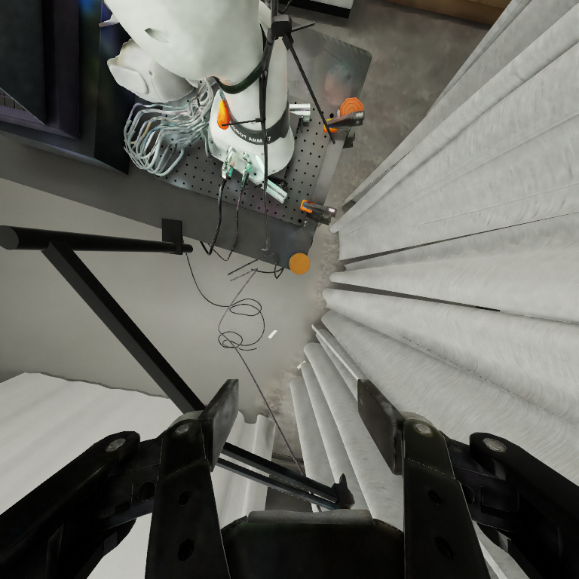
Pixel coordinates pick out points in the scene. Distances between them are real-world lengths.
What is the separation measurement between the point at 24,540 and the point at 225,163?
1.700 ft

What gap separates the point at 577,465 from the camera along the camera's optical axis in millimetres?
242

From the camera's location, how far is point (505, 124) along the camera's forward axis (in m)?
0.355

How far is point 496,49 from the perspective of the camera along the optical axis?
0.427 meters

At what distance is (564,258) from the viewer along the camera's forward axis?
10.86 inches

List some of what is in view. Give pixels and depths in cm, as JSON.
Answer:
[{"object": "round orange lid", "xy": [303, 264], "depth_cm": 55.4}]

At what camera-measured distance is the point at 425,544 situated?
3.1 centimetres

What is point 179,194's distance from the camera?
520 mm

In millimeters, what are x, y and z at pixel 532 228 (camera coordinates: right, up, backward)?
(507, 127, -360)

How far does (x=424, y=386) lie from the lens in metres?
0.452

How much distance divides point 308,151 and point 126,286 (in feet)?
5.833

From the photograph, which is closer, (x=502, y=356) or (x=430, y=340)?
(x=502, y=356)

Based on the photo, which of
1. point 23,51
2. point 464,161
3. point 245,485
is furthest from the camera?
point 245,485

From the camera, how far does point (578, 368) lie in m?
0.233

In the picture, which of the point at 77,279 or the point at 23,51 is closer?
the point at 77,279

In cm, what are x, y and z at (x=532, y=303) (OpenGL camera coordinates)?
(38.8, -2.2, -27.6)

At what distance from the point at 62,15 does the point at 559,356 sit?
105.9 cm

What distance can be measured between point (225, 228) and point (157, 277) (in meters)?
1.280
